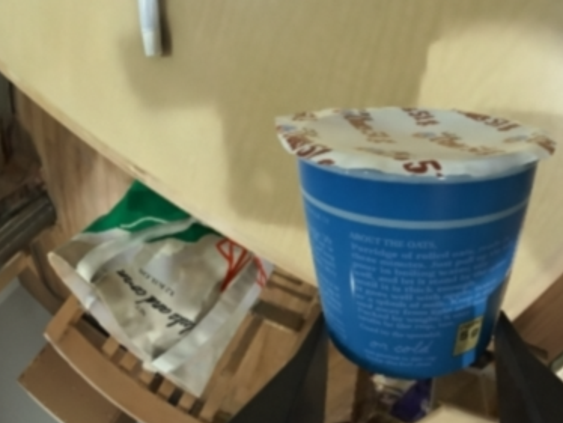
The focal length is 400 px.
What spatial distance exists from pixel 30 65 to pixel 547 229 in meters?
0.567

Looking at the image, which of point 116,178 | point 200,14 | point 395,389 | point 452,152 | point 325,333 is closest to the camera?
point 452,152

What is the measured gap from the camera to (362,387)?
1.575 meters

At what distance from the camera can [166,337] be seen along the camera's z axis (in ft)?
2.155

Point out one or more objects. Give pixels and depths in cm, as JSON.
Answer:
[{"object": "chair", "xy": [148, 405], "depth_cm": 69.5}, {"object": "blue cup", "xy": [410, 199], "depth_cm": 9.8}]

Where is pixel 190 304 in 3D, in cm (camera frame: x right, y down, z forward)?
(-16.3, 16.0, 68.0)

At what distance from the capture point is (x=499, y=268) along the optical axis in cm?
11.1

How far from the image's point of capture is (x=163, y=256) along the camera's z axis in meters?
0.697

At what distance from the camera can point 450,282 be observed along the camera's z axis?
4.25 inches

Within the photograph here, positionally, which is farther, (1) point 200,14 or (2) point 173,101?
(2) point 173,101

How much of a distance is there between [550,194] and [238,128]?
0.783ft

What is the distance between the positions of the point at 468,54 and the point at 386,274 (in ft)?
0.539

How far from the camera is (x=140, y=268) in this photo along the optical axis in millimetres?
685

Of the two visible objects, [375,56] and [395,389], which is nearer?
[375,56]

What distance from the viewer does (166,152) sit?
36.9 centimetres

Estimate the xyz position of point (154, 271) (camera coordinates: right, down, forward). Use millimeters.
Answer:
(-228, 107, 689)

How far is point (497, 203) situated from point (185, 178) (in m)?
0.317

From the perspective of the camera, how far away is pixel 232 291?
67.4cm
